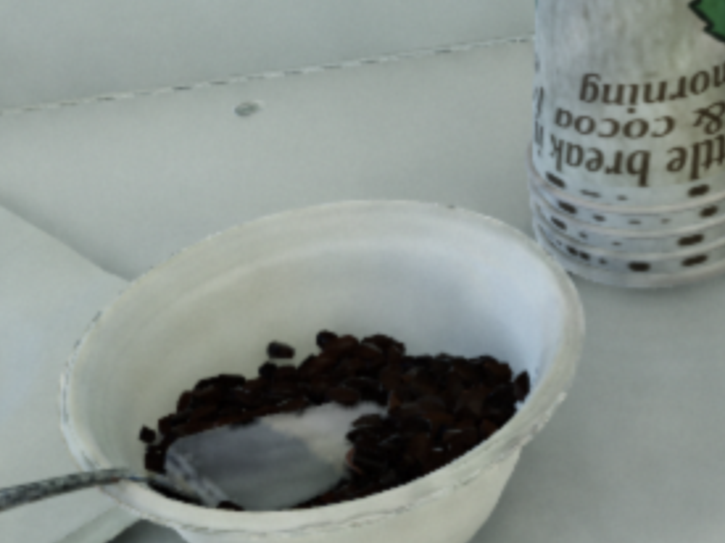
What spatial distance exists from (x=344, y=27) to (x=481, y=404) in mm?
324

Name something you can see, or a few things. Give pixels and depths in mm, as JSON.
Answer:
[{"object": "metal spoon", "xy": [301, 438], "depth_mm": 453}, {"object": "white bowl", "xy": [465, 272], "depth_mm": 479}]

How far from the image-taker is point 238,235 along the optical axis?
0.50 metres

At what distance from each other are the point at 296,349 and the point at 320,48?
25.8cm

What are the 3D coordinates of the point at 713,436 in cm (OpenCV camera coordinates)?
(10.7, 5.1, 46.4)

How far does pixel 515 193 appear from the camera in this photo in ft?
1.97

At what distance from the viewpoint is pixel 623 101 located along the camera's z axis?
50.1 centimetres

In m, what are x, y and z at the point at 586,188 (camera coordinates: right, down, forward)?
(0.077, -0.028, 0.523)

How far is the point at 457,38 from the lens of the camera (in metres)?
0.72

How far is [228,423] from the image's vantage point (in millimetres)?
458

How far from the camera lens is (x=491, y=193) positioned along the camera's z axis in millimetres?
604

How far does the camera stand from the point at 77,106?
0.74m

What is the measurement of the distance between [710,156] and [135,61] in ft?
1.07

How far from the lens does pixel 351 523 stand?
1.230ft
